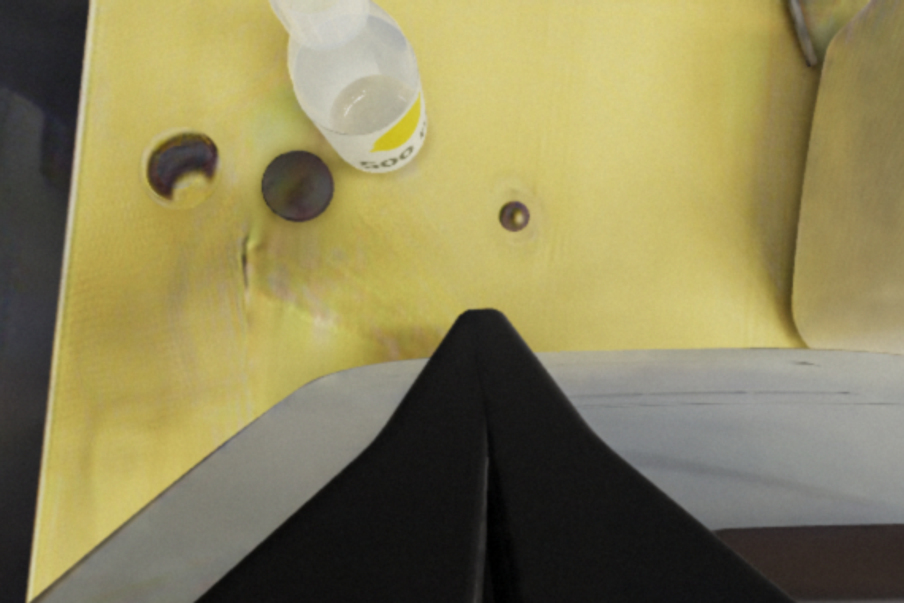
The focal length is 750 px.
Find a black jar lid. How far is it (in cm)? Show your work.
Location: (302, 199)
Edges: (262, 186), (334, 186)
Size in pixels = 334 - 262 = 72 px
Physical size ≈ 4.6 cm
Depth = focal length × physical size / size in pixels = 750 × 4.6 / 72 = 47.9 cm
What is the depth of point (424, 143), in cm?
48.8
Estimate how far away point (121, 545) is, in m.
0.122
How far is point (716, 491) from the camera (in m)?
0.119
